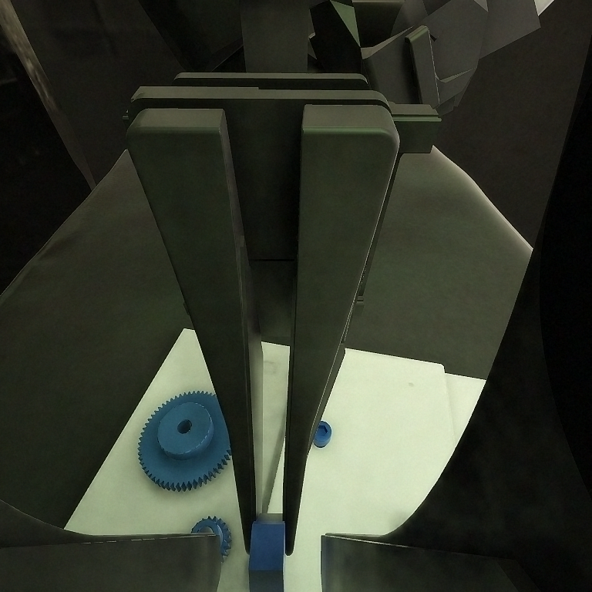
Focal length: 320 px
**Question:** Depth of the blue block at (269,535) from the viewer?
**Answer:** 87 mm

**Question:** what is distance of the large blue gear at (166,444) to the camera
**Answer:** 197 mm

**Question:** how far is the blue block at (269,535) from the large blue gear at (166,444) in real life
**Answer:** 134 mm

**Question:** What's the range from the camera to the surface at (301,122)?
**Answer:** 75 mm

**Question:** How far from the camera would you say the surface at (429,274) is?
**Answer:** 353 mm

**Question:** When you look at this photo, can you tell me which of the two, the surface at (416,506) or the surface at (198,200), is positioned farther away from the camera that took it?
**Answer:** the surface at (416,506)

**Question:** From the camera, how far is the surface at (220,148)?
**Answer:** 67 mm

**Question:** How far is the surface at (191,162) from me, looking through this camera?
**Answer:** 69 mm

